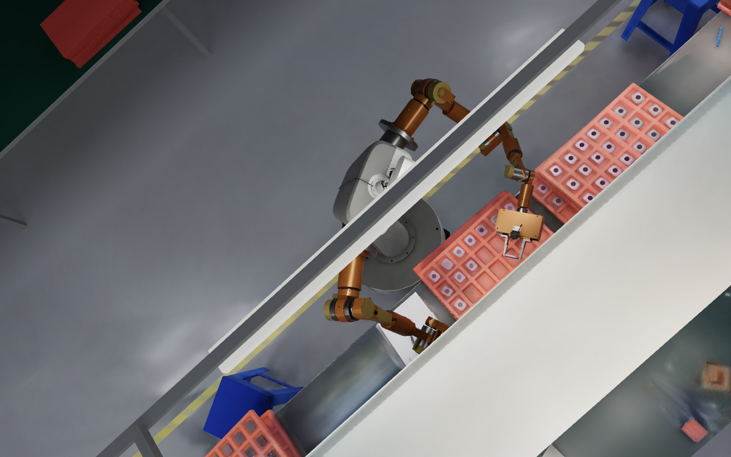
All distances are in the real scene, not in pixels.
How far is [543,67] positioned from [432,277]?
1018mm

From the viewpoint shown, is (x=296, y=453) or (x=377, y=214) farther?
(x=296, y=453)

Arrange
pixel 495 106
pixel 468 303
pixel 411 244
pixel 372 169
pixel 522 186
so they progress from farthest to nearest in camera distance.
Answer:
1. pixel 411 244
2. pixel 468 303
3. pixel 522 186
4. pixel 372 169
5. pixel 495 106

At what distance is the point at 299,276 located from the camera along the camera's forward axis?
140.3cm

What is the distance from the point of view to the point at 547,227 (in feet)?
6.82

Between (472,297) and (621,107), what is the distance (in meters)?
0.94

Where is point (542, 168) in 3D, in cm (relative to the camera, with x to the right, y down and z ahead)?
(70.2, -23.9, 211.8)

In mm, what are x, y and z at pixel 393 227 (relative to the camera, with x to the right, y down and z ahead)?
(129, -4, 2438)

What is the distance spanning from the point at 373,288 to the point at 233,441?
957 mm

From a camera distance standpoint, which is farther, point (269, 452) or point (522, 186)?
point (269, 452)

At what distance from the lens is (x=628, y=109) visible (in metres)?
2.07

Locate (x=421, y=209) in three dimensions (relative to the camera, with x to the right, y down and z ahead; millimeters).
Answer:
(289, -95, 2738)

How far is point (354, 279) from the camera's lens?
1782 millimetres

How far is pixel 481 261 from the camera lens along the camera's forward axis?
83.52 inches

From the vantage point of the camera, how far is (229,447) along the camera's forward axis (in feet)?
7.32

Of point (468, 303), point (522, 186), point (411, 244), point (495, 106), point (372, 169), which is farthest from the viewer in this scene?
point (411, 244)

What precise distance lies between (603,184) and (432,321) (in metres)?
0.83

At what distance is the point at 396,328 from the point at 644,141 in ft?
3.87

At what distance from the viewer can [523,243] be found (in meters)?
1.88

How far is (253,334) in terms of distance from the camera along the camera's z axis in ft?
4.65

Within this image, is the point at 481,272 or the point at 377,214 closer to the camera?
the point at 377,214

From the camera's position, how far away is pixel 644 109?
6.741 ft

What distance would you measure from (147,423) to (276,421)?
89.9 cm
